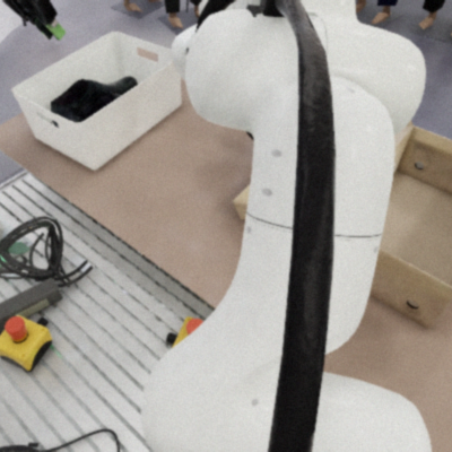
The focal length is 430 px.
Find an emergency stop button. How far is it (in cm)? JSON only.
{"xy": [28, 340], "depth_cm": 80.3}
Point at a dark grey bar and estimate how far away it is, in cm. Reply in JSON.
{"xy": [32, 304], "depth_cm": 87.1}
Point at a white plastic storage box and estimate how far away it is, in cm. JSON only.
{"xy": [90, 141], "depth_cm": 93.8}
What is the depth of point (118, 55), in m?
1.185
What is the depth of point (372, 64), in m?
0.368
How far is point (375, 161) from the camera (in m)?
0.306
